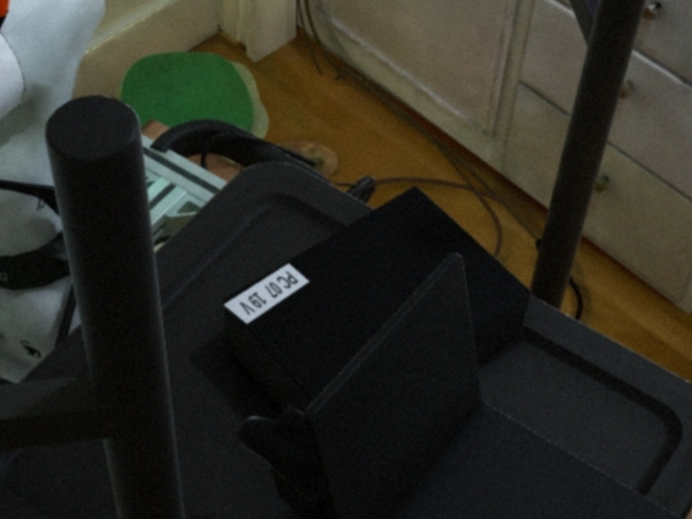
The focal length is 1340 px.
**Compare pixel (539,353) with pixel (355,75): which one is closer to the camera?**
pixel (539,353)

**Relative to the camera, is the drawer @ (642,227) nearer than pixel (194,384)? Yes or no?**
No.

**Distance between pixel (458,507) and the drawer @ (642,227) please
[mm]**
1546

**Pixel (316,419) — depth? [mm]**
823

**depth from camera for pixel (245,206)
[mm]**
1226

